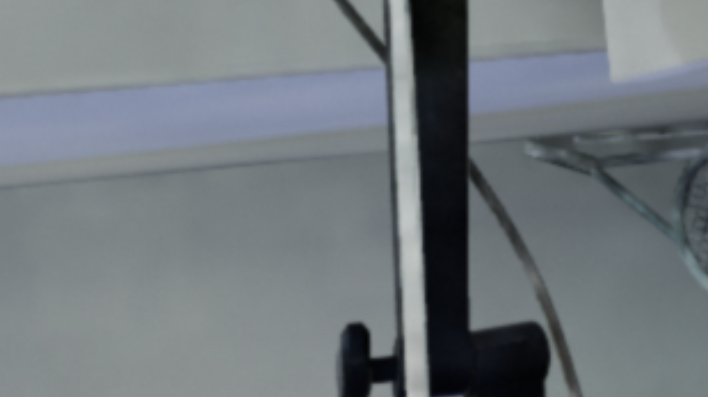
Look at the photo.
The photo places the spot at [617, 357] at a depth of 1.76 m.
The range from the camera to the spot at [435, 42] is 0.46 m.
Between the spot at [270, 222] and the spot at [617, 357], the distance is 0.48 m.
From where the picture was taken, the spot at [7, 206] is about 1.58 m away.
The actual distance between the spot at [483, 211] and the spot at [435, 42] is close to 1.27 m.
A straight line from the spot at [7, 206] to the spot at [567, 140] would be 0.69 m long.
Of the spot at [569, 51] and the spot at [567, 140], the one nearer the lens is the spot at [569, 51].
